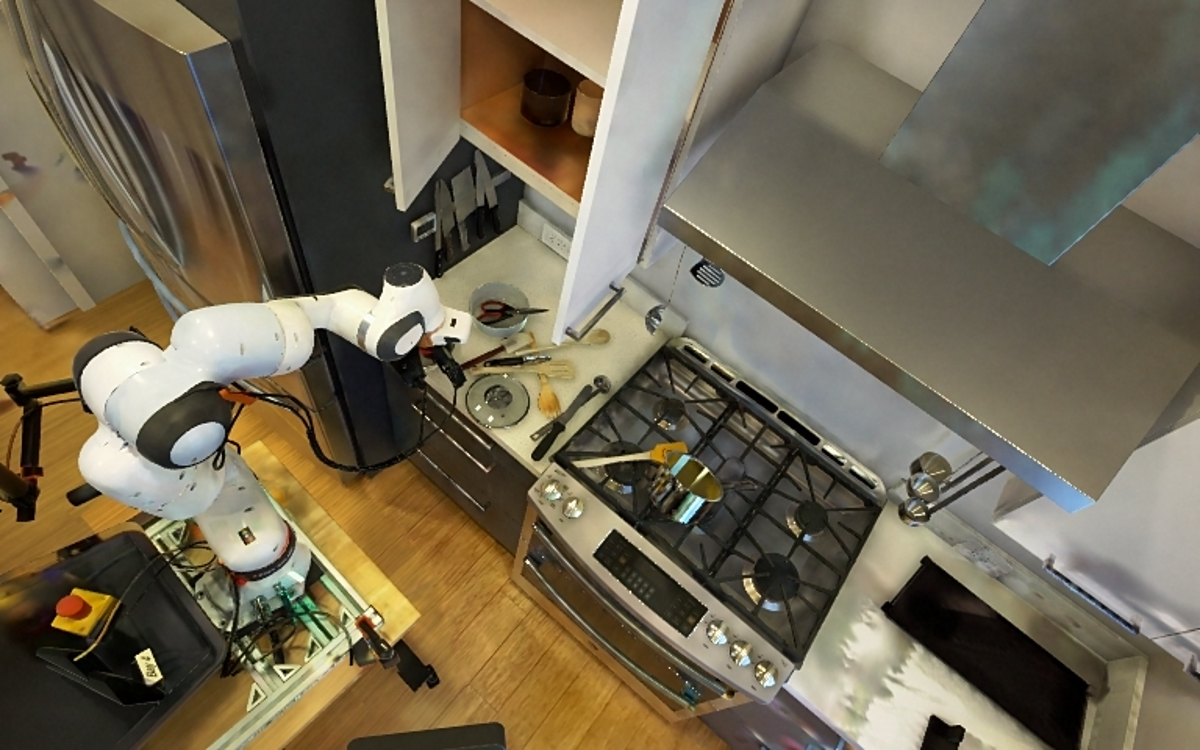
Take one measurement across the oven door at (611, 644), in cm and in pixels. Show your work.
Real size ~ 75.4 cm
Endpoints: (515, 558), (694, 717)
Size in pixels = sqrt((694 - 515)**2 + (717 - 558)**2) = 239 px
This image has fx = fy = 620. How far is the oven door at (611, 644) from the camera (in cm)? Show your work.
Depth = focal length * real size / size in pixels = 620 * 75.4 / 239 = 195.6 cm
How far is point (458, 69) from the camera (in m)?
1.358
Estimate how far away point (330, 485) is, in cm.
240.7
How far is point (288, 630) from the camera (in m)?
1.318
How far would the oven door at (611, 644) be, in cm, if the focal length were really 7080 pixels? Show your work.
Depth = focal length * real size / size in pixels = 7080 * 75.4 / 239 = 2233.6 cm
